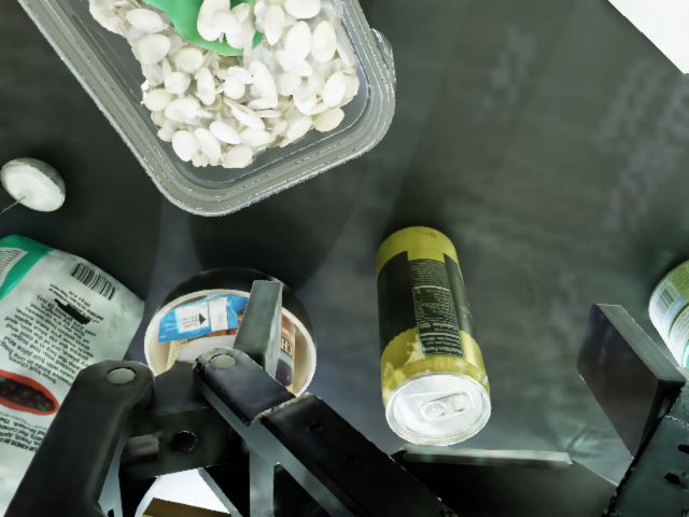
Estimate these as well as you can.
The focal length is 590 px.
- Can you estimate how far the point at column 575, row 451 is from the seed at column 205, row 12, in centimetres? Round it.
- 48 centimeters
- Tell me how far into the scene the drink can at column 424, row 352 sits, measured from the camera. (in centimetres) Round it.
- Roughly 30 centimeters from the viewpoint.
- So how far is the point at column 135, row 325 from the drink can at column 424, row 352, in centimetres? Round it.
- ~23 centimeters
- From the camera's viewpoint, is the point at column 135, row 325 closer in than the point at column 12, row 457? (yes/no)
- no
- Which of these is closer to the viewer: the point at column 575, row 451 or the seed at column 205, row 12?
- It looks like the seed at column 205, row 12 is nearer.
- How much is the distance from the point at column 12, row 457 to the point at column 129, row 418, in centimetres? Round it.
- Straight line: 25 centimeters.
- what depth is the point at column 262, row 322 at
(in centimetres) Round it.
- That's 14 centimeters.
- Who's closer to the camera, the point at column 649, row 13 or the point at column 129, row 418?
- The closer one is the point at column 129, row 418.
